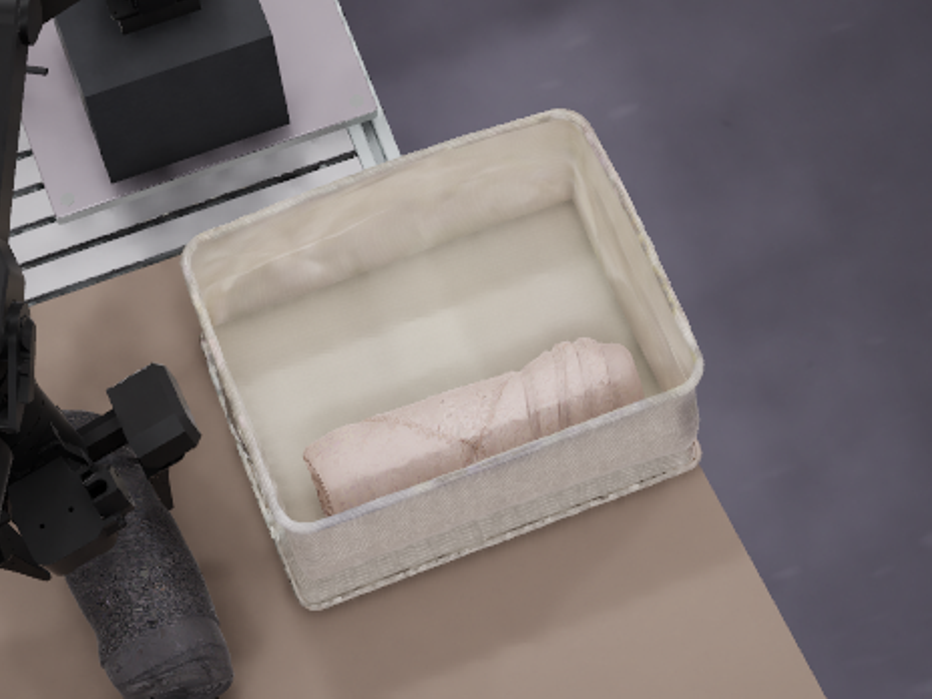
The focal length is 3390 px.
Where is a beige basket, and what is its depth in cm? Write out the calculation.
Location: (370, 306)
Endpoints: (231, 431), (662, 268)
Span in pixels = √((662 − 231)² + (431 − 268)²) = 461 px
Actual span ≈ 29.6 cm
Distance from the camera = focal length × actual span ÷ span in pixels = 3390 × 29.6 ÷ 461 = 217.7 cm
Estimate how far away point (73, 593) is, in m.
2.178
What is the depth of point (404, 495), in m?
2.084
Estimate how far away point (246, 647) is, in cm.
219.5
